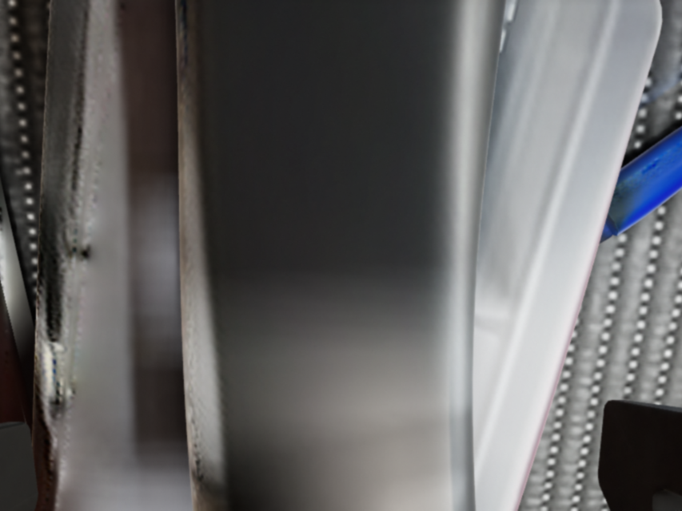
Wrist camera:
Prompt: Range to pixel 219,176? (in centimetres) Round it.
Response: 8

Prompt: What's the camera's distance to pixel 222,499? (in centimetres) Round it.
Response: 9

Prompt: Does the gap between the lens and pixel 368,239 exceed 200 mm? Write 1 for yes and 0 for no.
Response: 0

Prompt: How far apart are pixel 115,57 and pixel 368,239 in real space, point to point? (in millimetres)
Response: 60

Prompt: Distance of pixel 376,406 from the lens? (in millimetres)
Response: 91

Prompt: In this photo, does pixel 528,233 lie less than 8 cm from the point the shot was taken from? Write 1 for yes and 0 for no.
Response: 0

